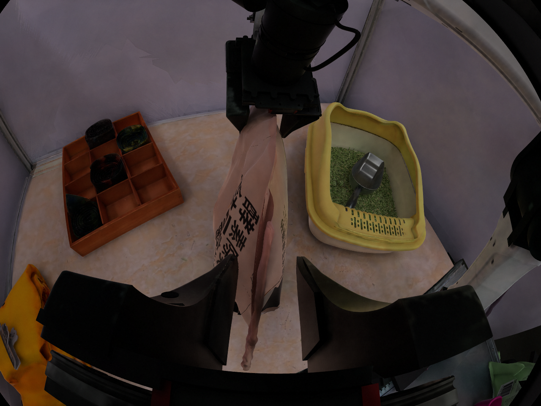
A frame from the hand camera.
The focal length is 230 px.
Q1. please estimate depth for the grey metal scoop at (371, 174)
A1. 22.0 in, roughly.

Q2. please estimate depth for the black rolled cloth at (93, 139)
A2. 17.5 in, roughly.

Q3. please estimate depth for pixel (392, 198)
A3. 21.4 in, roughly.

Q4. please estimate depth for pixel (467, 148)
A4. 17.1 in, roughly.

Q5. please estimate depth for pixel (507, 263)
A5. 5.1 in, roughly.

